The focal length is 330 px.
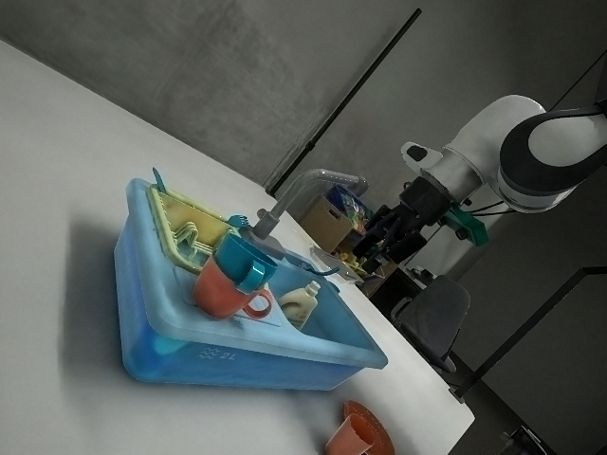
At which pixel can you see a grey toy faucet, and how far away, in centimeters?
(263, 237), 53.5 centimeters

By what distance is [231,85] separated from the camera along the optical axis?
1.25 m

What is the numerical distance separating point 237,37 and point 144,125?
0.44 m

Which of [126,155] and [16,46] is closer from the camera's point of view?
[126,155]

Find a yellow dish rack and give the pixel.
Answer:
[185, 211]

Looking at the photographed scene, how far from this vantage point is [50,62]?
3.023 feet

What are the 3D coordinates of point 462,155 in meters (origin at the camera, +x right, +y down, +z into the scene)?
(0.238, -0.107, 0.501)

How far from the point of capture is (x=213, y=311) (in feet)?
0.96

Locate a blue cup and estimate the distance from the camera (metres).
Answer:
(233, 248), 0.282 metres

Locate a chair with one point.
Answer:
[431, 309]

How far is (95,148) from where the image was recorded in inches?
27.13

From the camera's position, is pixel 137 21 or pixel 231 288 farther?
pixel 137 21

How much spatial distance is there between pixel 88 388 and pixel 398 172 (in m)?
2.24

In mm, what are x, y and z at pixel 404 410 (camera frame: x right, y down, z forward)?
(197, 359, 654)

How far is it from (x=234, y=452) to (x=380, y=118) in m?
1.80

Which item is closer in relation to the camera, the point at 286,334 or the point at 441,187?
the point at 286,334

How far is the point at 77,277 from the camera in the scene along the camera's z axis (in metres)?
0.37

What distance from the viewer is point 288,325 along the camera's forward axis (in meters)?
0.39

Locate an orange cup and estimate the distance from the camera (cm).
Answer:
(219,302), 28.8 cm

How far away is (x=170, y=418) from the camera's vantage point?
1.016 ft

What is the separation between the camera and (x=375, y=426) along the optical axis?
52.7 centimetres

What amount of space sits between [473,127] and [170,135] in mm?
1055
